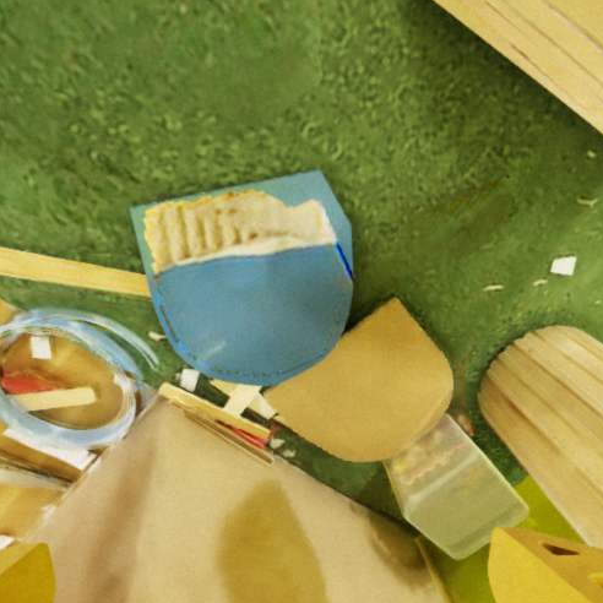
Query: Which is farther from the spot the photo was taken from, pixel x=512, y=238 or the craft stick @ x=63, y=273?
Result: I'd go with pixel x=512, y=238.
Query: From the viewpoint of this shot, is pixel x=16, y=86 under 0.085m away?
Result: No
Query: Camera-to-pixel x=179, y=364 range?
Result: Approximately 0.172m.
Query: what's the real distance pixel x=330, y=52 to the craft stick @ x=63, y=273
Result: That's roughly 0.117m.
